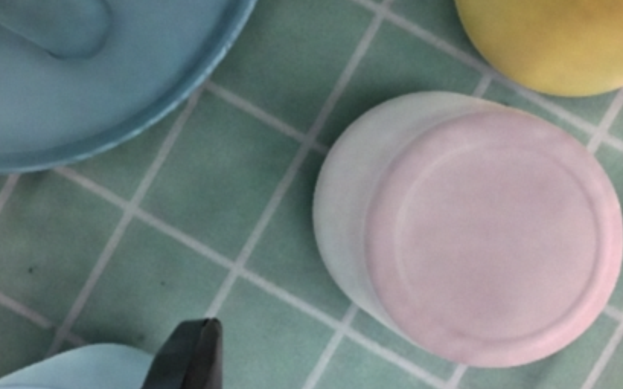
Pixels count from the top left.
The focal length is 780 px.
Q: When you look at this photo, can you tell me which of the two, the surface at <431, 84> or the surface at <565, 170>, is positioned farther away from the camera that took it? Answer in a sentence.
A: The surface at <431, 84>, it's more distant.
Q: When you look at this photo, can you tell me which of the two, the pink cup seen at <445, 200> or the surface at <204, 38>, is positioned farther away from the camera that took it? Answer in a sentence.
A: The surface at <204, 38>, it's more distant.
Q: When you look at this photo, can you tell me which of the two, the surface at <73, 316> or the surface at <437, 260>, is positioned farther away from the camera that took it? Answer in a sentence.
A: The surface at <73, 316>, it's more distant.
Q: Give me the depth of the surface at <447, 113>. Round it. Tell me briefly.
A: Around 18 cm.
